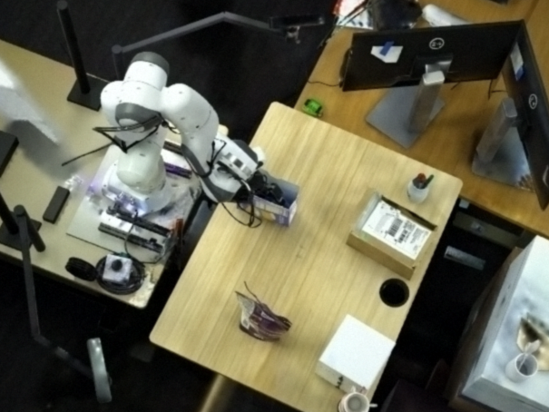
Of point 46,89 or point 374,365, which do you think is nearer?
point 374,365

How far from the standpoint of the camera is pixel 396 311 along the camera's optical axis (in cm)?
319.2

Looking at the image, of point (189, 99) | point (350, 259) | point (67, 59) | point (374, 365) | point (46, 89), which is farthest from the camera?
point (67, 59)

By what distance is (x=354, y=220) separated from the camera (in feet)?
10.416

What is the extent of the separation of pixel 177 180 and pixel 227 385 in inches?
37.80

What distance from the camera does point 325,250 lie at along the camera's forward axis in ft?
10.699

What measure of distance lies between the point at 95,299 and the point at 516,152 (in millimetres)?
1650

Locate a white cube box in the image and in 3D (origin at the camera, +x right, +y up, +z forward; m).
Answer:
[354, 353], at (0.228, -0.422, 2.970)

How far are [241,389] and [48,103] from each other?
130.5 centimetres

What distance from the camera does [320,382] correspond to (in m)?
3.100

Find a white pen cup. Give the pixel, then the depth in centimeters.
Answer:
(415, 193), 326.6 centimeters

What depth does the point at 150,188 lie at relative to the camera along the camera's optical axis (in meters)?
3.174

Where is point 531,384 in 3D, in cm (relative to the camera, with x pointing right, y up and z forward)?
(73.9, -51.3, 298.7)

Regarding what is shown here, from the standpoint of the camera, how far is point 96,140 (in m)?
3.448

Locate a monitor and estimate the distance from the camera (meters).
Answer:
(527,152), 3.431 meters

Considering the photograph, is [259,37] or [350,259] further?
[259,37]

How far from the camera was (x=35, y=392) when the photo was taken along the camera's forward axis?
391.7 centimetres

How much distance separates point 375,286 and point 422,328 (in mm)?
915

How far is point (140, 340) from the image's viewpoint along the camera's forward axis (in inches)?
157.75

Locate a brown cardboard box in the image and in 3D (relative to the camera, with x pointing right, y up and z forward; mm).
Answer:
[378,223], at (319, -54, 3169)

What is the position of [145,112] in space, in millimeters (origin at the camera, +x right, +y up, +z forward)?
(-329, 240, 2654)

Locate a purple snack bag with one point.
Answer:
(258, 325)
